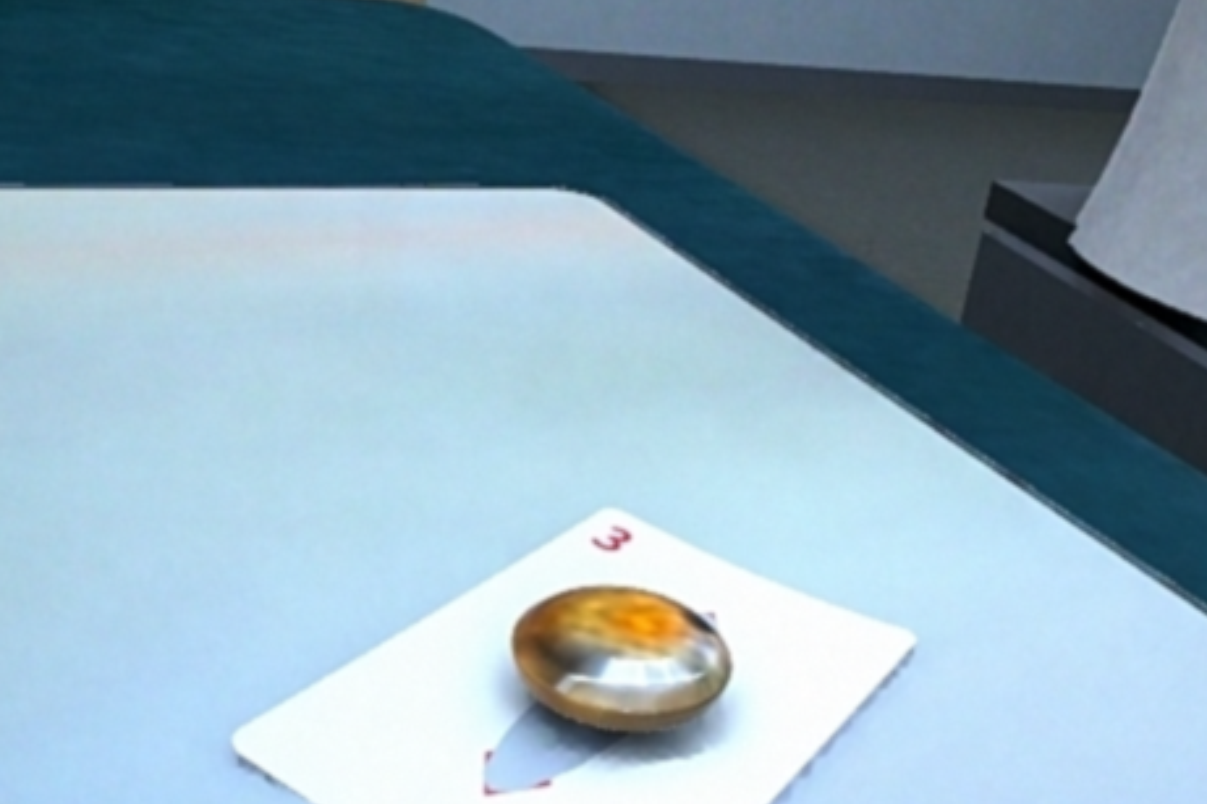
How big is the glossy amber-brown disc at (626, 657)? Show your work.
Physical size ≈ 2.9 cm
Endpoints: (513, 657), (729, 657)
Size in the image = 729 - 513 = 216 px
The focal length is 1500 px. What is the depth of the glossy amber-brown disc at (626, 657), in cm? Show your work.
Depth = focal length · physical size / size in the image = 1500 · 2.9 / 216 = 20.1 cm
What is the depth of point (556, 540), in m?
0.238
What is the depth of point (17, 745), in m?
0.176
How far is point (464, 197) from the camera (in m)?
0.411
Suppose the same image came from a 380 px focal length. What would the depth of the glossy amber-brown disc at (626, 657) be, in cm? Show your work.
Depth = focal length · physical size / size in the image = 380 · 2.9 / 216 = 5.1 cm
